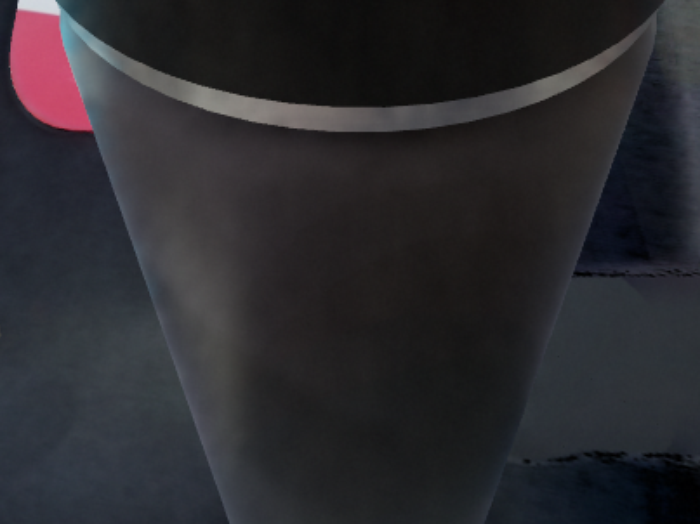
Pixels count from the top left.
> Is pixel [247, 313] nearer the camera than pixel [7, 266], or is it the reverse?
The nearer one is pixel [247, 313].
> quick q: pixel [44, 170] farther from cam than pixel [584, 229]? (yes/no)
yes
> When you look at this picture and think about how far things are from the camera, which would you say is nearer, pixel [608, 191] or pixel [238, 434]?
Pixel [238, 434], by the look of it.
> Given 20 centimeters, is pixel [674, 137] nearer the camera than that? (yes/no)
no
